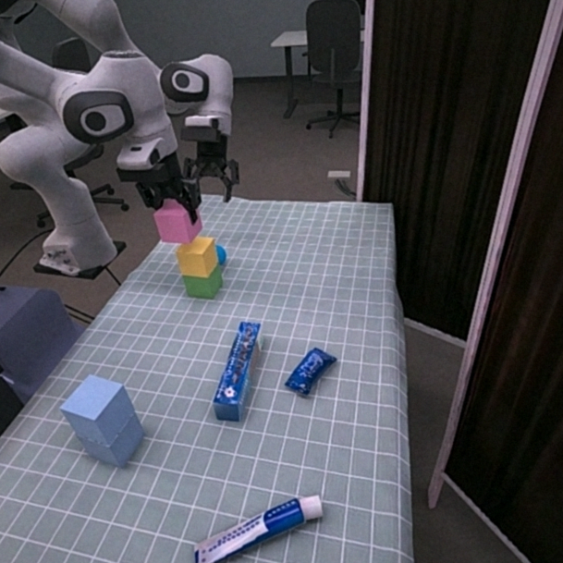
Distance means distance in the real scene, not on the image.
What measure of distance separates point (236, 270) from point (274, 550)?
0.699 metres

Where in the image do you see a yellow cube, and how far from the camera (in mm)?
[195,253], 971 mm

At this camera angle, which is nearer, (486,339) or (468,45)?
(486,339)

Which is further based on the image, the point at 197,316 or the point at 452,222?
the point at 452,222

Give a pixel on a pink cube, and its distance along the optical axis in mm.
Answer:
(170, 223), 889 mm

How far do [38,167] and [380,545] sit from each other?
101.6 cm

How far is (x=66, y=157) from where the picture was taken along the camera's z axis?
1029mm

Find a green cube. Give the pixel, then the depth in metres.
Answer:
(202,287), 1.035 metres

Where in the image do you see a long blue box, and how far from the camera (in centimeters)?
(237, 374), 78.6 centimeters

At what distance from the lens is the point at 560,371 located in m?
0.730

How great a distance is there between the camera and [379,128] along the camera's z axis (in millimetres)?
1282

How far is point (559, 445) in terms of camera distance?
795mm

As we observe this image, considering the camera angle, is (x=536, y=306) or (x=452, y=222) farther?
(x=452, y=222)

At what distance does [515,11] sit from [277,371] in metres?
0.973

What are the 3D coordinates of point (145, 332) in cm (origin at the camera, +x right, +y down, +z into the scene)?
(-31.9, 11.9, 97.5)

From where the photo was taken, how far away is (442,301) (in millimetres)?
1521

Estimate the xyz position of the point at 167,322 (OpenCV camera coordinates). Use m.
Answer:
(-0.272, 0.097, 0.997)

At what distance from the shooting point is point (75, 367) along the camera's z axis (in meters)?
0.902

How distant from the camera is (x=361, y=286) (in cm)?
105.3

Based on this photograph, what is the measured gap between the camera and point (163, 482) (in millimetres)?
688

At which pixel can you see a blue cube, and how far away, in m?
(85,410), 0.640 m

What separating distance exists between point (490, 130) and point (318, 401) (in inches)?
34.00
